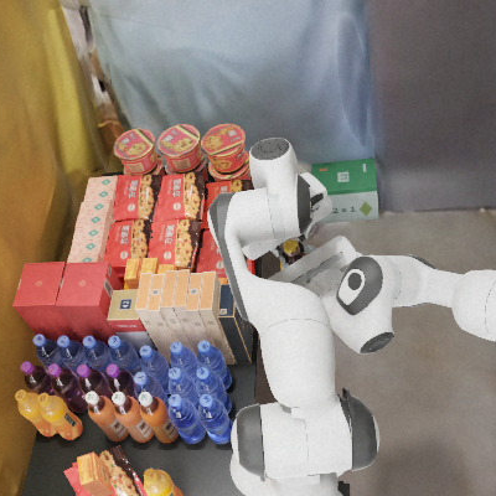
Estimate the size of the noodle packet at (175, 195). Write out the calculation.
Real size ≈ 14.1 cm
Edges: (158, 197), (204, 194)
Size in the image = √((204 − 158)² + (197 − 194)²) = 46 px
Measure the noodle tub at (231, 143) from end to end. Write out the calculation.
Real size ≈ 15.6 cm
Edges: (223, 124), (223, 174)
Size in the image = 174 − 124 = 50 px
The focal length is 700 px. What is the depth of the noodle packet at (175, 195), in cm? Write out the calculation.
Distance from the camera = focal length × real size ÷ size in the image = 700 × 14.1 ÷ 46 = 214.6 cm
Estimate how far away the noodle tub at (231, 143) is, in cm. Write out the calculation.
Distance from the camera = focal length × real size ÷ size in the image = 700 × 15.6 ÷ 50 = 218.4 cm
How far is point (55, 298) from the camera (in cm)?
183.0
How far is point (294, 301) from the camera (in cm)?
106.7
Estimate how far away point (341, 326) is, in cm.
130.9
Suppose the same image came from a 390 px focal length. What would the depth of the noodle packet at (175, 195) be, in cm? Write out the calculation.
Distance from the camera = focal length × real size ÷ size in the image = 390 × 14.1 ÷ 46 = 119.5 cm
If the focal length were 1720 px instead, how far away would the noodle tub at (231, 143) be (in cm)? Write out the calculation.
Distance from the camera = focal length × real size ÷ size in the image = 1720 × 15.6 ÷ 50 = 536.6 cm
